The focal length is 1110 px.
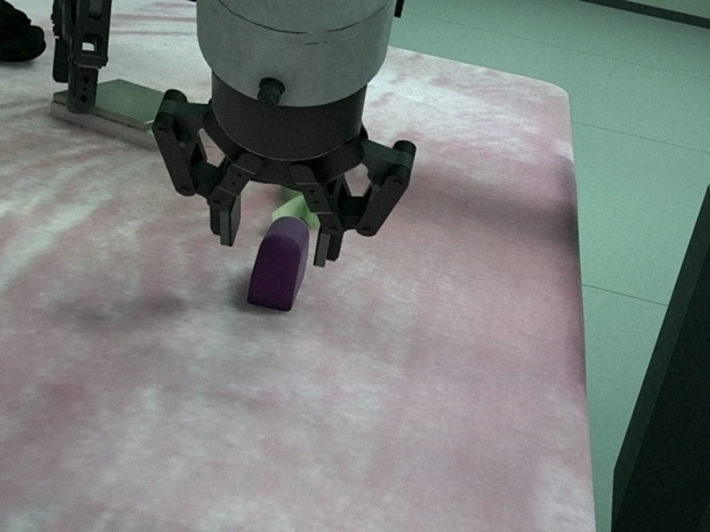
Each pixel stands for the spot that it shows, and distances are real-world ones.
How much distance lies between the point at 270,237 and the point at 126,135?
0.30 metres

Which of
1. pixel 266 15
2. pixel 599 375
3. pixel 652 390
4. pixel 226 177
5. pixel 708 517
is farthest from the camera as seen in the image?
pixel 599 375

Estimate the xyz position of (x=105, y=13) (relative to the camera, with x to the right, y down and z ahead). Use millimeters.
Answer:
(-191, -194, 848)

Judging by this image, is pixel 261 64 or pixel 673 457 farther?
pixel 673 457

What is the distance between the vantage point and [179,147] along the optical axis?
0.58 m

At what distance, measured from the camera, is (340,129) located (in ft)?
1.72

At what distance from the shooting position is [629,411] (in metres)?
2.33

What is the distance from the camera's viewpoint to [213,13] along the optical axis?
46.2 cm

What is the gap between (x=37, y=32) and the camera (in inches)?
41.39

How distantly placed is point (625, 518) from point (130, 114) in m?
0.66

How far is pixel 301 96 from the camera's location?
48.1 centimetres

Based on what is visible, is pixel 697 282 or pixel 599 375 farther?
pixel 599 375

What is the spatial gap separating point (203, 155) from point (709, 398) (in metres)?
0.68

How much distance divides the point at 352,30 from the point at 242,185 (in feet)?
0.49

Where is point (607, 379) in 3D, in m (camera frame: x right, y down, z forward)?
(0.556, 0.250, 2.454)

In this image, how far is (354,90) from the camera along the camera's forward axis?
1.614 feet

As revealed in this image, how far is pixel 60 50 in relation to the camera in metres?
0.96
